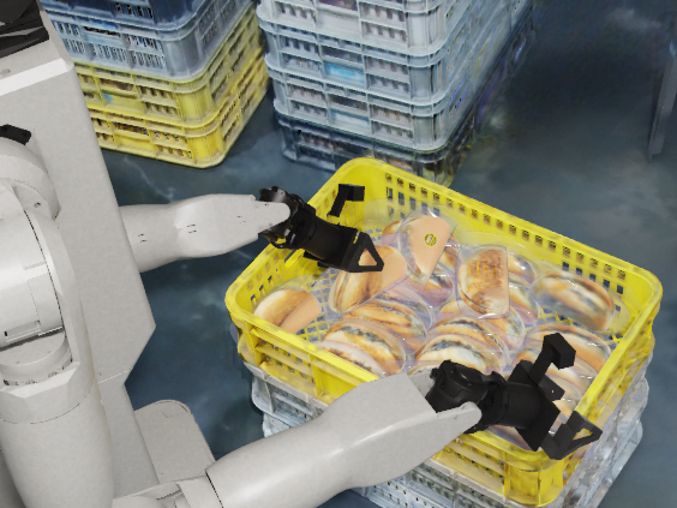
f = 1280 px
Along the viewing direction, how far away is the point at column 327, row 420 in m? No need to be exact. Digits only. 1.5
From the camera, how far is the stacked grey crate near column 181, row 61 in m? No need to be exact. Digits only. 2.7
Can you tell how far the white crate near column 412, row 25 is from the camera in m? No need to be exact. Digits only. 2.5
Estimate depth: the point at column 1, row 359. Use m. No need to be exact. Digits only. 1.3
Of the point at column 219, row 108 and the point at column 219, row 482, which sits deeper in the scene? point at column 219, row 108
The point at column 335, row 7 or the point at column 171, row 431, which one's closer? point at column 171, row 431
